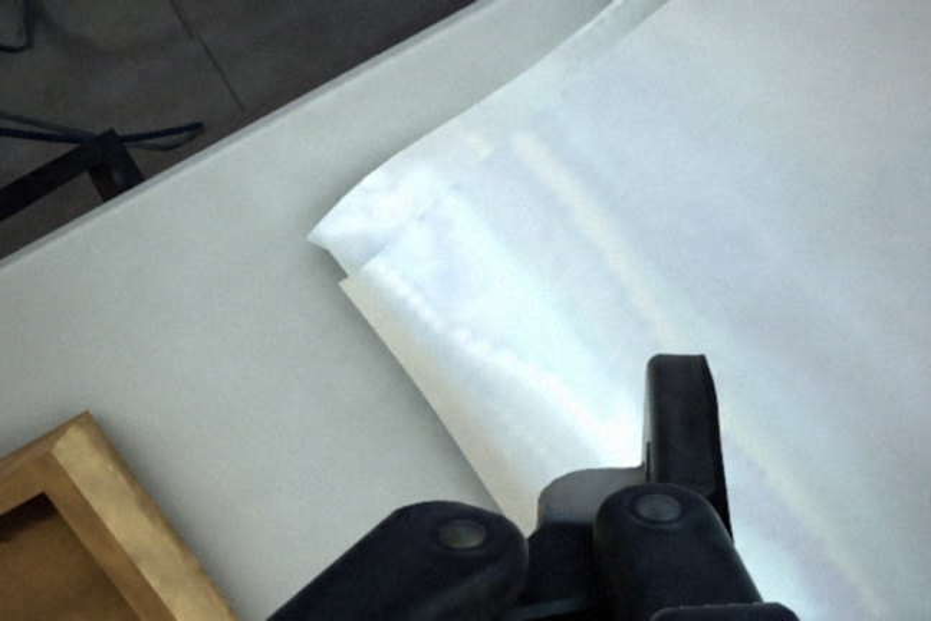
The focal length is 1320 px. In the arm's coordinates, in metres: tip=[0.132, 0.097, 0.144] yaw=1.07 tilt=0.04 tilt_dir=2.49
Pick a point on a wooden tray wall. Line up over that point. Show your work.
Wooden tray wall: pixel (105, 509)
Where the gripper would land: (715, 174)
Error right in the picture ~ -0.147 m
Error up in the picture ~ -0.087 m
Picture right, in the arm's axes = (cos(yaw), sin(yaw)) = (cos(1.07), sin(1.07)) = (0.480, 0.877)
Picture up, in the arm's axes = (-sin(yaw), cos(yaw)) = (-0.877, 0.480)
Move = error right * picture right + error up * picture up = -0.147 * (0.480, 0.877) + (-0.087) * (-0.877, 0.480) = (0.006, -0.171) m
New position = tip + move = (0.132, 0.097) + (0.006, -0.171) = (0.138, -0.074) m
Length of the move = sqrt(0.006**2 + (-0.171)**2) = 0.171 m
Already lined up (within 0.02 m)? 0.171 >= 0.02, so no
